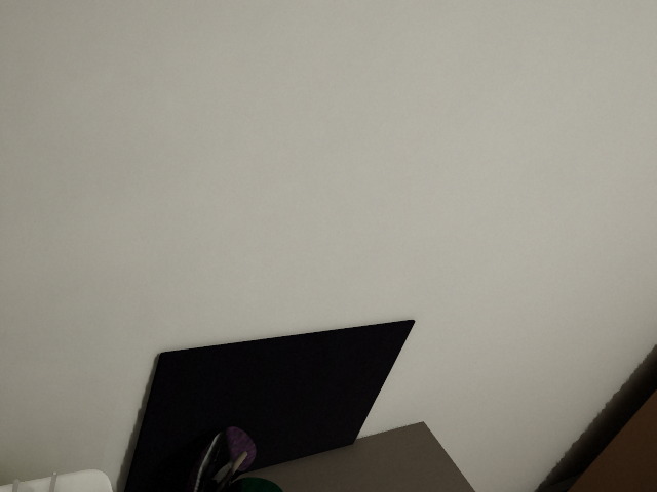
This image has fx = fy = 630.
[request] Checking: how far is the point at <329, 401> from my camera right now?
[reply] 1112 millimetres
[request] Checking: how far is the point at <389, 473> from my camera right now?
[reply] 1228 millimetres
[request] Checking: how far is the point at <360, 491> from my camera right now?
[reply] 1169 millimetres
